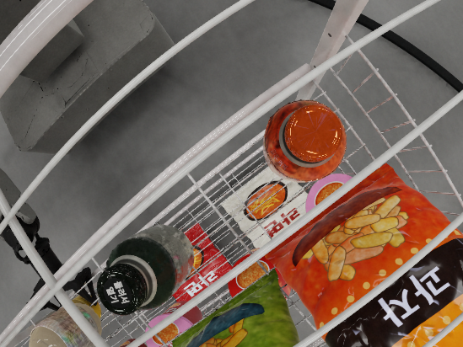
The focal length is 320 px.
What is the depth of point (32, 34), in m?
0.053
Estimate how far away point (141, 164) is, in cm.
90.4
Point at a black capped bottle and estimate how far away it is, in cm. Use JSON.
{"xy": [148, 249], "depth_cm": 24.1}
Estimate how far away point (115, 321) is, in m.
0.953
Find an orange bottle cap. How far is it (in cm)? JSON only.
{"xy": [302, 136], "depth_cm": 19.8}
